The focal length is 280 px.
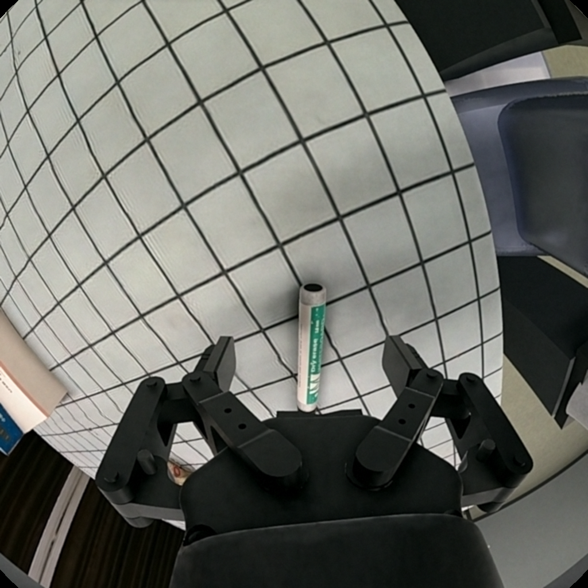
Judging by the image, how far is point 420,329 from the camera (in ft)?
0.619

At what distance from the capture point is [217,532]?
0.156ft

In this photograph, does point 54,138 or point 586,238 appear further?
point 586,238

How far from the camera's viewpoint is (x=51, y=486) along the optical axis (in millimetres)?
332

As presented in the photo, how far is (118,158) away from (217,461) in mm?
170

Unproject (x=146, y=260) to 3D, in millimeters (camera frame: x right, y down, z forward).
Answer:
(-98, -22, 165)

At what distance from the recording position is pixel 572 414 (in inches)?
8.81

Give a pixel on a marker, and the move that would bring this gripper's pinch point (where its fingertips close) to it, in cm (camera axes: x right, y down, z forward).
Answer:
[308,302], offset (-0.1, -2.5, 0.2)

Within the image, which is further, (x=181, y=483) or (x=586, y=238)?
(x=181, y=483)

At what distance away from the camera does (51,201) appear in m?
0.141

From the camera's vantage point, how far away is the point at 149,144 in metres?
0.131

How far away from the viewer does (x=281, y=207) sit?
0.150 meters

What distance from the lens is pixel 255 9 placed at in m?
0.095

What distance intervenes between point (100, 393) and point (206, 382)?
21.9 cm

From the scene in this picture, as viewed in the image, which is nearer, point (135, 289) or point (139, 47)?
point (139, 47)

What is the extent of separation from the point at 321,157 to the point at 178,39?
4.48 inches

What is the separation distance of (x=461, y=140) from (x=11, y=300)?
0.408 metres

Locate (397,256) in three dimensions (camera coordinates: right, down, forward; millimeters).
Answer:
(64, -23, 163)
